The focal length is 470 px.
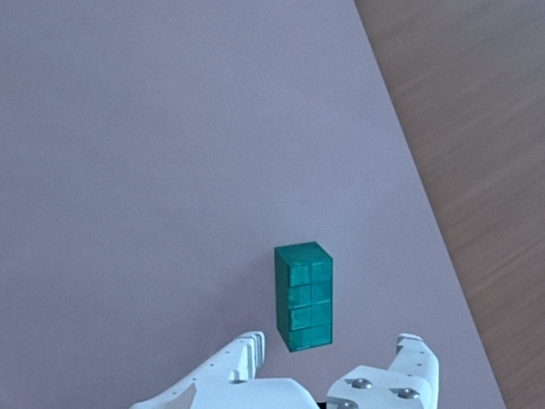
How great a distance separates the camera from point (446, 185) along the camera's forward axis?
8.93 inches

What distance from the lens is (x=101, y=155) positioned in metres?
0.177

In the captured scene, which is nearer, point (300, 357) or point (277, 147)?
point (277, 147)

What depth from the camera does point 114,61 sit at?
6.64 inches

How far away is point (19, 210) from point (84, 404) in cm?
8.8

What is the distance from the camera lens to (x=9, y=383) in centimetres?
19.3

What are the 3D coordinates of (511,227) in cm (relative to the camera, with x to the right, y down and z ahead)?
(12.8, 1.2, 24.6)

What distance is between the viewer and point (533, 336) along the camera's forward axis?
0.275 meters

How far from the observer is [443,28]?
0.663 feet

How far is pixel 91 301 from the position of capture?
0.192 metres

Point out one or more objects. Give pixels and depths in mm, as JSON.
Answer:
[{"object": "teal brick", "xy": [297, 291], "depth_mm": 193}]

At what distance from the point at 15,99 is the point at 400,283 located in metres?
0.183

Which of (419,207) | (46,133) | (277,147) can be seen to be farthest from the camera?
(419,207)

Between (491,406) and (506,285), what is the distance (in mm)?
78

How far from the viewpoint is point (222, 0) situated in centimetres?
17.2

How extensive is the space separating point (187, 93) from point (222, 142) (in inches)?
0.90

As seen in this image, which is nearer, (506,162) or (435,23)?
(435,23)

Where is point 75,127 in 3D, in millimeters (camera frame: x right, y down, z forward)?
(-71, -28, 172)
